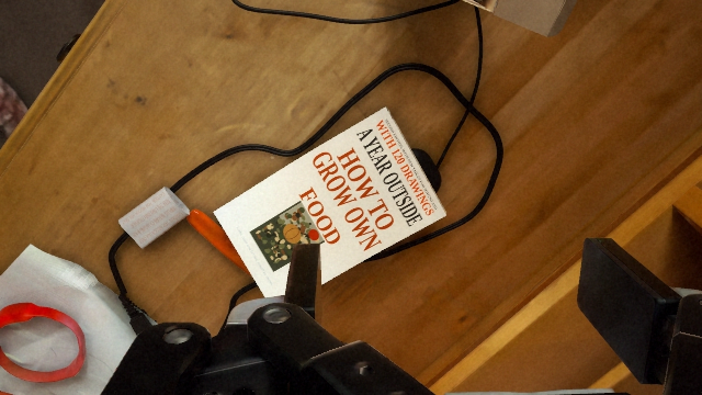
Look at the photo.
how far away is the white paperback book located at <338, 198> from the camera in this shot Answer: Approximately 50.8 centimetres.
Of pixel <514, 380> and pixel <479, 316>, which one is farther from the camera? Answer: My answer is pixel <479, 316>.
i need the depth for pixel <506, 115> Answer: Roughly 52.3 centimetres from the viewpoint.
What's the length of the vector from the red band located at <12, 316> to pixel <506, 115>? Answer: 48.7 centimetres
Say the depth of the red band located at <12, 316>. Answer: Estimated at 54.7 centimetres.
